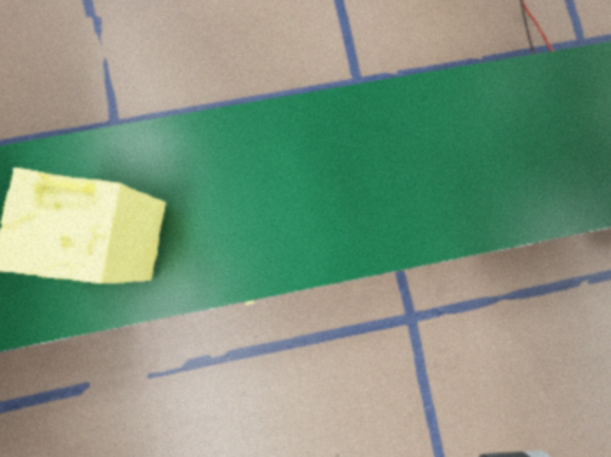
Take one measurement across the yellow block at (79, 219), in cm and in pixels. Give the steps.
Actual size ≈ 5.8 cm
Edges: (71, 279), (86, 179)
Size in the image = √((86 − 71)² + (279 − 179)²) = 101 px
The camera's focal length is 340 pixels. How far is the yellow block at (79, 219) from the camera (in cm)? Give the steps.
Depth = focal length × actual size ÷ size in the image = 340 × 5.8 ÷ 101 = 19.5 cm
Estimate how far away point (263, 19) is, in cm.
34.5
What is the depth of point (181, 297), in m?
0.25
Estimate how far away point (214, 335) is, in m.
0.32
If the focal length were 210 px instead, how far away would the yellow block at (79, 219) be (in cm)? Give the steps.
Depth = focal length × actual size ÷ size in the image = 210 × 5.8 ÷ 101 = 12.1 cm
